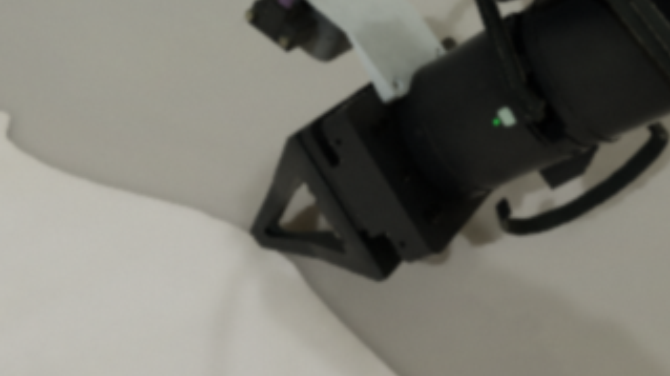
1. Please report the distance between the lens and the point at <284, 267>. In cm, please. Round it. Number only.
36
2. How much distance separates the camera from the point at <261, 295>? In cm, please. Round it. Number only.
35
3. Between the point at <22, 221> and the point at <414, 87>, which is at greater depth?
point at <22, 221>
4. Can you tell how far the point at <57, 297> is from the camera? In cm, please. Round it. Number only.
34
5. From the camera, how far is the point at <303, 358>? In cm, please. Round it. Number only.
33
